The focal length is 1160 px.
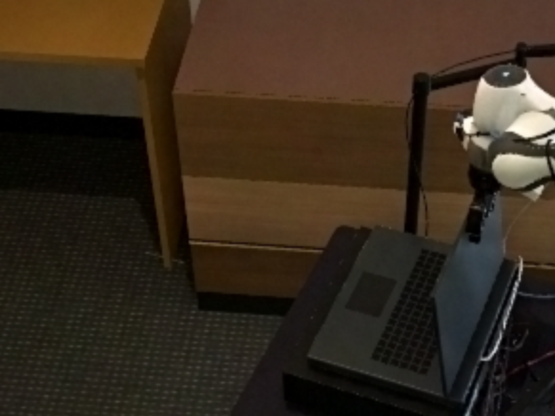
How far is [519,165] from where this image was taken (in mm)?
1816

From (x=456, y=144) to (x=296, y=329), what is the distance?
29.06 inches

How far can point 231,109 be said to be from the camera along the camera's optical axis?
290.4 cm

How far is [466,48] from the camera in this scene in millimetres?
2999

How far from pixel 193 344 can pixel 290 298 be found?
0.308 metres

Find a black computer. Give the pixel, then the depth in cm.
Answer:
[428, 310], 227.1 cm

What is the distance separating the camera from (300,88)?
289.3cm

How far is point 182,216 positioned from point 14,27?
83.8 centimetres

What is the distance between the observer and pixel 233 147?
9.796ft

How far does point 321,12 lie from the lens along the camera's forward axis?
3.135 meters

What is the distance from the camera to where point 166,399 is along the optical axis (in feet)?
10.451

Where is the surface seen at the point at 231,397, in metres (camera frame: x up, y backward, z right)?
(-0.522, -3.183, -0.126)

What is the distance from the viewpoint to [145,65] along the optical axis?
304.1cm

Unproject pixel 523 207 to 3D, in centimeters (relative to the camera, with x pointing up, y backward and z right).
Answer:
(0.3, -299.5, 63.6)

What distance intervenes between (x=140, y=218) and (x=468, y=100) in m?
1.297
